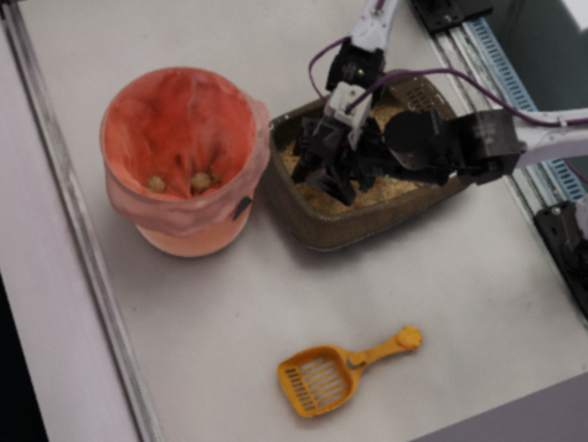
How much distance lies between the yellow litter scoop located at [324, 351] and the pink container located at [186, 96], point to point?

About 0.47 m.

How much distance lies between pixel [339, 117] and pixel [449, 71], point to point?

About 0.15 m.

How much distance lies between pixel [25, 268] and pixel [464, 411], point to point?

About 0.93 m.

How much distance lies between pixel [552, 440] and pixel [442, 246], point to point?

About 0.78 m.

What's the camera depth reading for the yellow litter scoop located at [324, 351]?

1.54 m.

